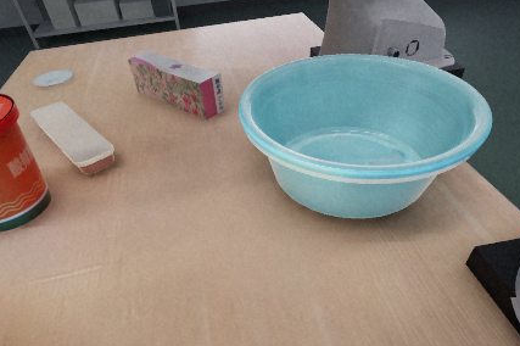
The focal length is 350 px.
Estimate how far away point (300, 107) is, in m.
0.452
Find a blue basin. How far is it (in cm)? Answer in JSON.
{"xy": [350, 154], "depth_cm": 43.8}
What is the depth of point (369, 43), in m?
0.513
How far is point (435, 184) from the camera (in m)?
0.393
